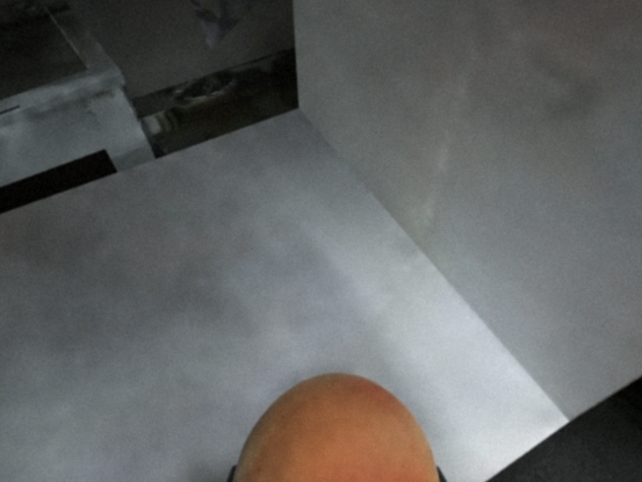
Looking through the camera, pixel column 480, row 382 is about 245 mm away.
Judging by eye, pixel column 34, row 150 is 733 mm from the camera.
From where the picture was taken, pixel column 309, row 292 is about 280 mm away.
Pixel column 399, row 237 is more remote from the camera than pixel column 482, row 463 by 83 mm.
Of the pair pixel column 438, row 193 and pixel column 246, row 93, the one farther out is pixel column 246, row 93.
